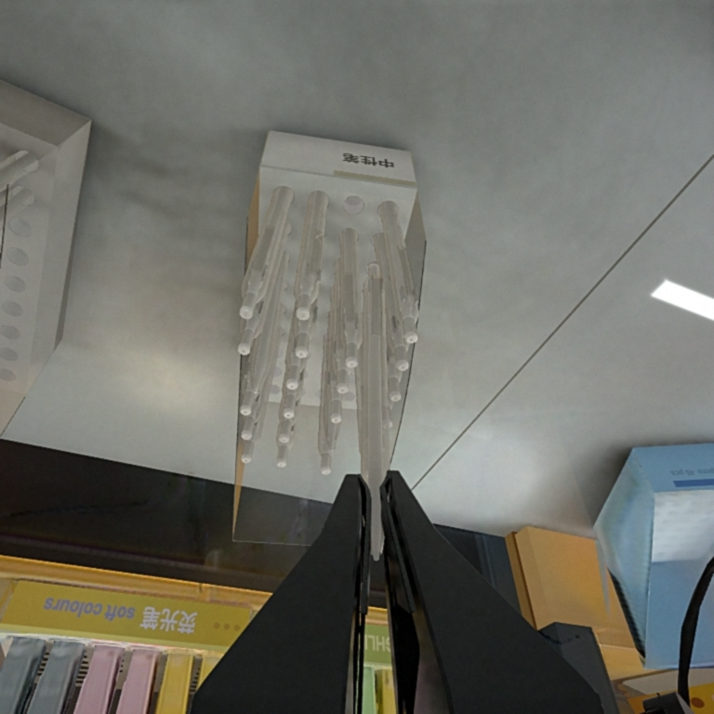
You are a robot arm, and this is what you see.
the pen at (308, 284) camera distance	18 centimetres.
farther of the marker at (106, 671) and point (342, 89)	The marker at (106, 671).
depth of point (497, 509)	55 centimetres.
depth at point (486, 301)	35 centimetres.
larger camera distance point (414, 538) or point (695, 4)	Point (695, 4).
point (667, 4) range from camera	23 centimetres.
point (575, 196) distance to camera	29 centimetres.
